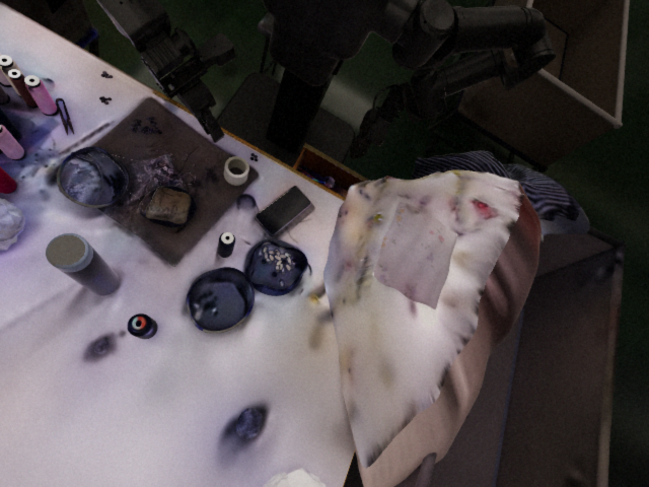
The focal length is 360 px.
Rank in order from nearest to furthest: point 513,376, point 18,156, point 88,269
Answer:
point 88,269, point 18,156, point 513,376

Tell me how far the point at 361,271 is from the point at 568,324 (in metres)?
0.96

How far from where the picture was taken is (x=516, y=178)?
4.116 feet

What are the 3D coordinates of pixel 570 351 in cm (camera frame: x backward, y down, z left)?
(-130.7, 39.2, -89.3)

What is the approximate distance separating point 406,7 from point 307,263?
0.62 meters

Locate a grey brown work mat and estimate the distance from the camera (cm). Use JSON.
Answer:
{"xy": [198, 150], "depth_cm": 99.1}

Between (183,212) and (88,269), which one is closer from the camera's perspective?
(88,269)

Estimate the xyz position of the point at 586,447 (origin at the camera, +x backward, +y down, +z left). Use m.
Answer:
(-1.094, 0.621, -0.797)

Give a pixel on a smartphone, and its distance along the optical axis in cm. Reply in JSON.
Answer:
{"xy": [272, 222], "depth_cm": 97.9}

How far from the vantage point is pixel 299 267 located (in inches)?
38.51

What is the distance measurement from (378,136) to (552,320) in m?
1.06

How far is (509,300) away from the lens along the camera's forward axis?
3.106ft

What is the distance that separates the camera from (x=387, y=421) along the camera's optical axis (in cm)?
84.5

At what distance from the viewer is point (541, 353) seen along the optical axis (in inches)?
55.72

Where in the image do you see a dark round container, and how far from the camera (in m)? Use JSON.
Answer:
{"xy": [224, 303], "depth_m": 0.889}

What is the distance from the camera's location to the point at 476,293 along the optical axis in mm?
920

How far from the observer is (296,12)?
786mm

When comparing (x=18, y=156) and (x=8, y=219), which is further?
(x=18, y=156)

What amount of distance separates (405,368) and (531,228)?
54.6cm

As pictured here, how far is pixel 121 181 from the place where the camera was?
2.952 ft

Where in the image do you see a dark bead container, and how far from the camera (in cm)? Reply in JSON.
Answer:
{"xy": [271, 284], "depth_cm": 93.9}
